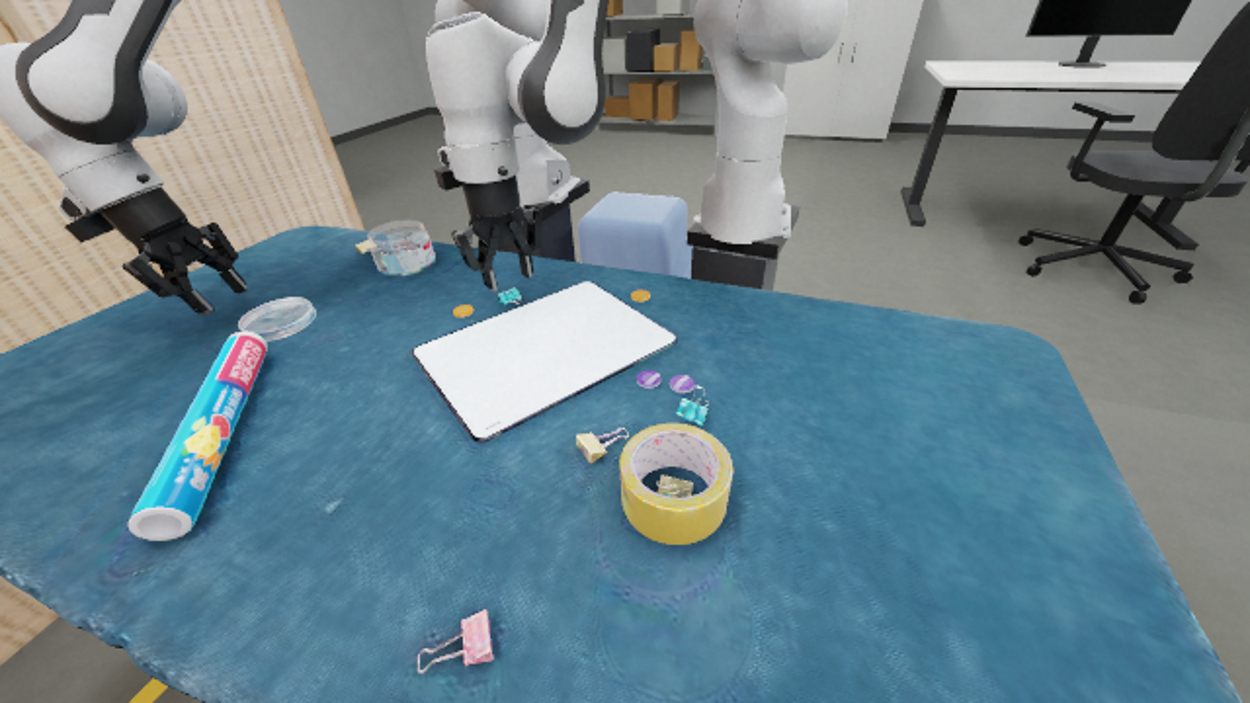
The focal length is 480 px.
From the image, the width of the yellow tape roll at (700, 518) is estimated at 9 cm.
